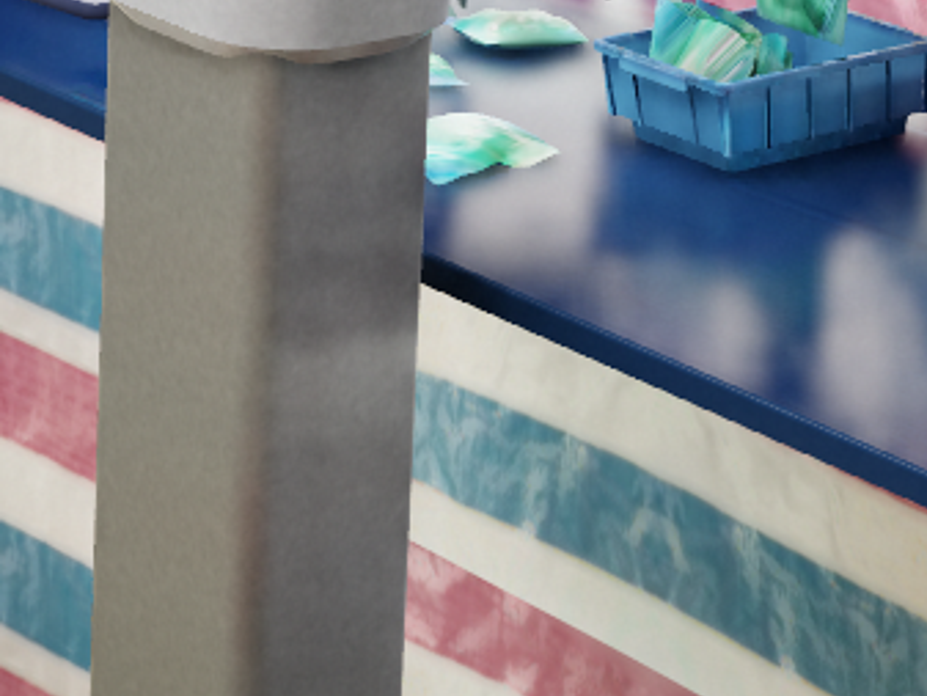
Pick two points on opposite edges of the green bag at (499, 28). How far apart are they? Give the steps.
Real size ≈ 6.8 cm
Edge pixels: (451, 26), (582, 33)
Size in pixels = √((582 - 451)² + (33 - 26)²) = 131 px
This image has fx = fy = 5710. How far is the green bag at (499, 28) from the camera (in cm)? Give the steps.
Distance = focal length · real size / size in pixels = 5710 · 6.8 / 131 = 296.4 cm
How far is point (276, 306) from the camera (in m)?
2.49
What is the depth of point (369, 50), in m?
2.48
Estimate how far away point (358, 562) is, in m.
2.56
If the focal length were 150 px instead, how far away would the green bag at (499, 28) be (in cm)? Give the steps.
Distance = focal length · real size / size in pixels = 150 · 6.8 / 131 = 7.8 cm
